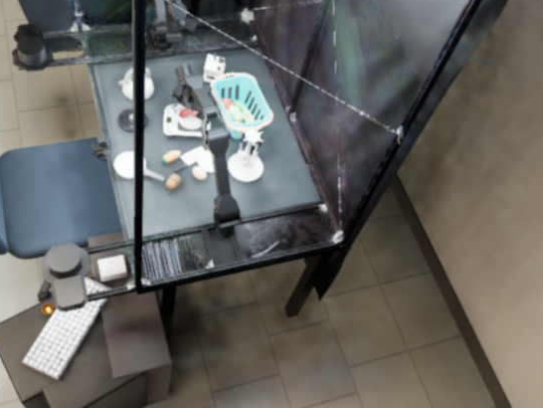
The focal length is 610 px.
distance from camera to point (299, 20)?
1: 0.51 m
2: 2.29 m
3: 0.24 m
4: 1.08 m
2
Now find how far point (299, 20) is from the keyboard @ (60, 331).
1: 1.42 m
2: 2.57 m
1
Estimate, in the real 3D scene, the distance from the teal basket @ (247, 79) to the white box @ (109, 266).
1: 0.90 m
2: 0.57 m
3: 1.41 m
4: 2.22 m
1
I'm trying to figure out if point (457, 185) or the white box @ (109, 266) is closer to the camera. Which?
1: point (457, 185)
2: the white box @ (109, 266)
2
